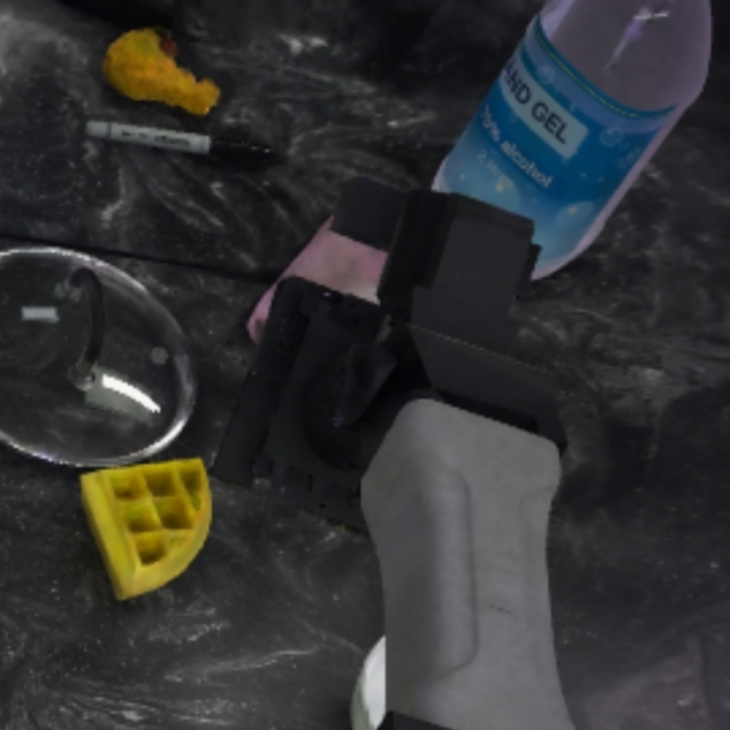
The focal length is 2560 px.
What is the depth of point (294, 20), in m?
1.83
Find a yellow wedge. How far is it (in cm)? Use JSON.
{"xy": [139, 530], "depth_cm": 149.0}
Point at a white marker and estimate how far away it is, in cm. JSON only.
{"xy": [99, 128], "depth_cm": 169.7}
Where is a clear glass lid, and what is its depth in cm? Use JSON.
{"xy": [33, 332], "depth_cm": 154.8}
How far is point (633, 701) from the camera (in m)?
1.55
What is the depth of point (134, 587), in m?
1.46
